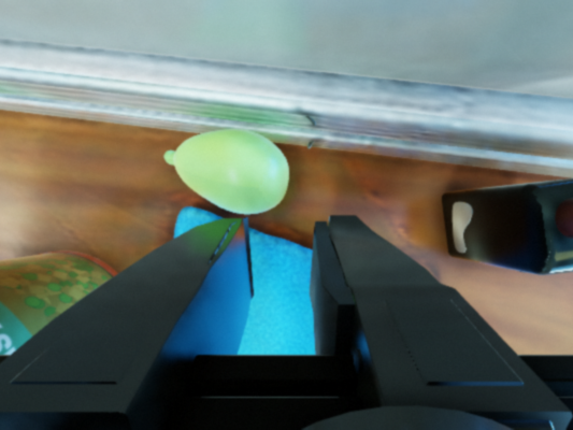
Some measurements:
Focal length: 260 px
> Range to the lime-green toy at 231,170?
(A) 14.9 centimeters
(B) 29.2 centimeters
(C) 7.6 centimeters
C
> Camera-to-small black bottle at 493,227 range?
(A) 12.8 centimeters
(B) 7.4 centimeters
B
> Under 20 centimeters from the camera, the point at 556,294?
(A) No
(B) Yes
B
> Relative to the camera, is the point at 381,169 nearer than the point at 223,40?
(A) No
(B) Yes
A
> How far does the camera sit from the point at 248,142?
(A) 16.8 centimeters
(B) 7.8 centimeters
B
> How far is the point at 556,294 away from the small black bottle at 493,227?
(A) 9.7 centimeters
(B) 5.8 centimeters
B
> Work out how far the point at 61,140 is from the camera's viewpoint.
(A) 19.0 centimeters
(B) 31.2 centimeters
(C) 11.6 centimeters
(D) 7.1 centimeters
C
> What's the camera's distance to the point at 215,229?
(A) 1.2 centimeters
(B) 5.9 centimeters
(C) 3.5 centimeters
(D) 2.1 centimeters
B
